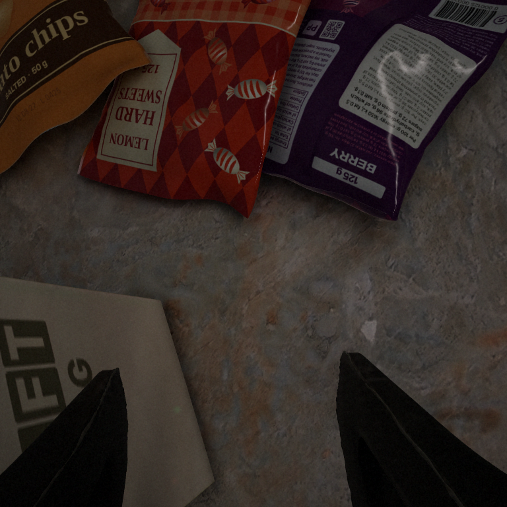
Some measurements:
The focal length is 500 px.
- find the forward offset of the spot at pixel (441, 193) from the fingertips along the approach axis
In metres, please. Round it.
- Around 0.18 metres forward.
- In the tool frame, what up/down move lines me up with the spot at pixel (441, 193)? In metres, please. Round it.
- It's 0.04 metres down.
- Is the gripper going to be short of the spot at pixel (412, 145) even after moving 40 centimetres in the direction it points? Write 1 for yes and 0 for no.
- 0
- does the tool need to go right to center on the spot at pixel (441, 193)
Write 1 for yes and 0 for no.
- 1
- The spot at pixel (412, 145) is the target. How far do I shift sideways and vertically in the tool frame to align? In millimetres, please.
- The sideways and vertical offset from the gripper's axis to the spot at pixel (412, 145) is 100 millimetres to the right and 17 millimetres down.
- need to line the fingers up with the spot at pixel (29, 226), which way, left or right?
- For the spot at pixel (29, 226), it's left.
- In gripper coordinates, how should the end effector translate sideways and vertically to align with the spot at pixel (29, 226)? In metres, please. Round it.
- Shift 0.14 metres to the left and 0.09 metres down.
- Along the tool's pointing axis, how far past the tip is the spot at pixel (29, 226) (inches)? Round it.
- Estimated 10 inches.
